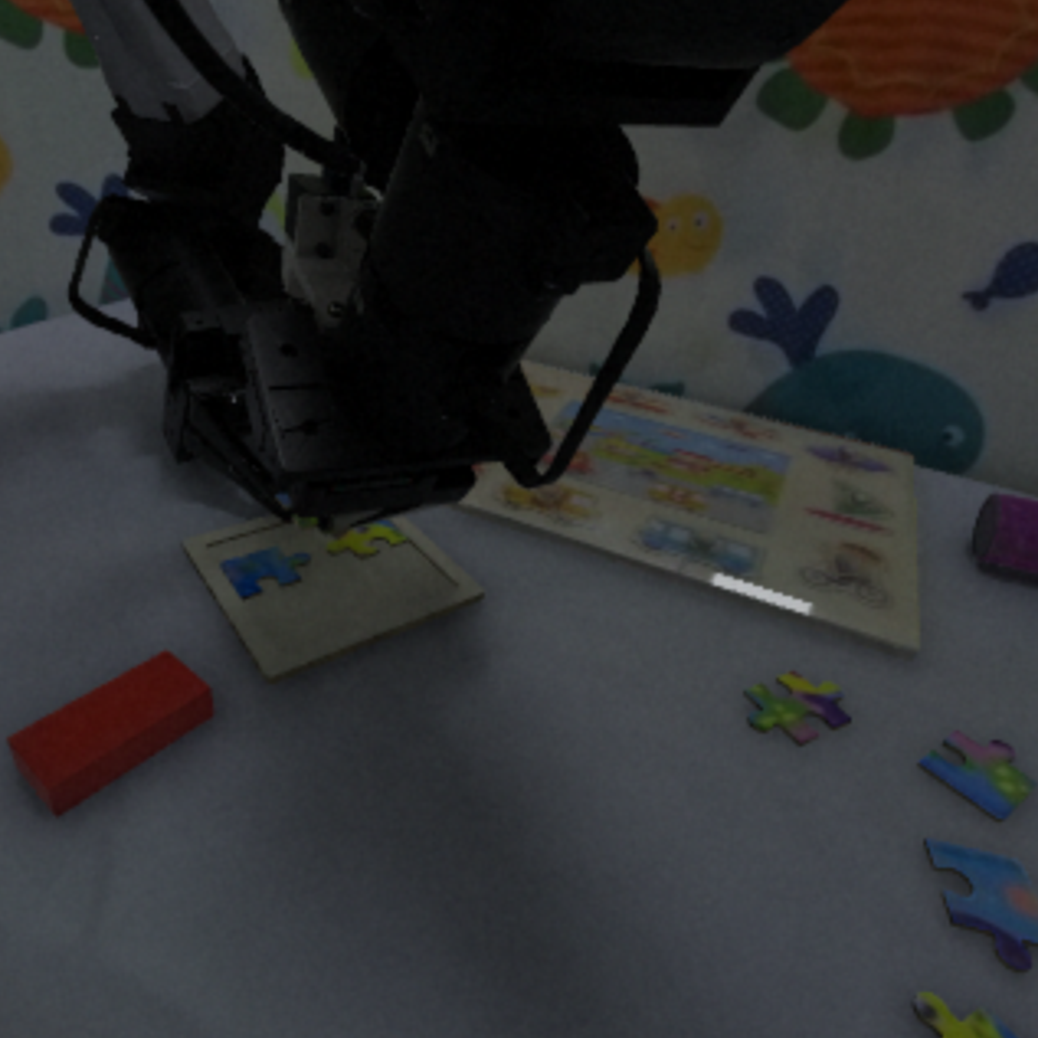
The real width of the red block is roughly 1.3 inches.
The estimated depth of the wooden puzzle tray from the camera is 13.0 inches.
The red block has a depth from the camera of 10.5 inches.
